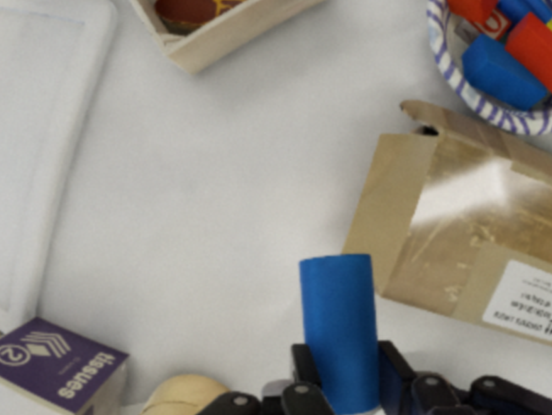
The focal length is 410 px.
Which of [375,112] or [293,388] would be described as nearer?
[293,388]

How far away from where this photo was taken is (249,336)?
334 mm

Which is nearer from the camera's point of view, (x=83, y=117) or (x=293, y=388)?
(x=293, y=388)

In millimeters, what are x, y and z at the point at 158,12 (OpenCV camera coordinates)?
(-91, -157, 297)

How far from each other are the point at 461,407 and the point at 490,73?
24.8 cm

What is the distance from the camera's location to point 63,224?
0.336m

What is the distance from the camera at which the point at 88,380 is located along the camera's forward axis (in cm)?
28.2

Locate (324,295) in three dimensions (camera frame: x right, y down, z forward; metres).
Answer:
(0.018, 0.032, 0.151)

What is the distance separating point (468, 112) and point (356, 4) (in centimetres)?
12.3

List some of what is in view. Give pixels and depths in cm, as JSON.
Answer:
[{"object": "tissue box", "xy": [60, 397], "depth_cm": 24.9}, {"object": "brown cardboard box", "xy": [537, 275], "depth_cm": 25.8}, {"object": "blue cylindrical block", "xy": [336, 339], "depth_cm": 14.6}]

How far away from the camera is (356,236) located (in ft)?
0.908

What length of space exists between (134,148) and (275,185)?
0.392 feet

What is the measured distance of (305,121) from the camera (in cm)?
31.5

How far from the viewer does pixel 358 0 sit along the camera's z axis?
30.2 cm

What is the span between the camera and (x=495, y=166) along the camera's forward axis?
0.812ft

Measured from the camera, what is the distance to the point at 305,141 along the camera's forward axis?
1.037 ft

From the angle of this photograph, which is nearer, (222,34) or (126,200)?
(222,34)

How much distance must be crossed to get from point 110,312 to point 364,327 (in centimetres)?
26.9
